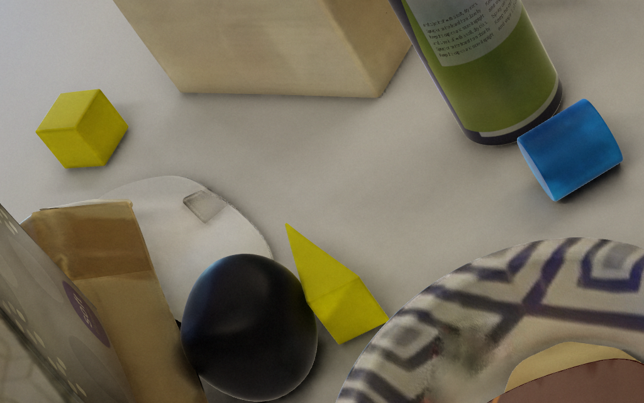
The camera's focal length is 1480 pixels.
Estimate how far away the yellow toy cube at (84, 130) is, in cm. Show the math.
Physical span ≈ 4.6 cm
Endpoints: (57, 97), (108, 160)
Span in pixels = √((108 - 57)² + (160 - 97)²) = 81 px
Depth = focal length · physical span / span in pixels = 1480 · 4.6 / 81 = 84.0 cm
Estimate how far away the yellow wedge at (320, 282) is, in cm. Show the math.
Physical span ≈ 2.0 cm
Endpoints: (304, 295), (344, 266)
Span in pixels = √((344 - 304)² + (295 - 266)²) = 49 px
Depth = focal length · physical span / span in pixels = 1480 · 2.0 / 49 = 60.4 cm
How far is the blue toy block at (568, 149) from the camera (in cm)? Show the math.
Physical span ≈ 3.8 cm
Endpoints: (532, 172), (608, 126)
Span in pixels = √((608 - 532)² + (172 - 126)²) = 89 px
Depth = focal length · physical span / span in pixels = 1480 · 3.8 / 89 = 63.2 cm
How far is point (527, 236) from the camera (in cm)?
61.1
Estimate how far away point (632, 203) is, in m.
0.597
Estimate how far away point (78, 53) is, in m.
0.893
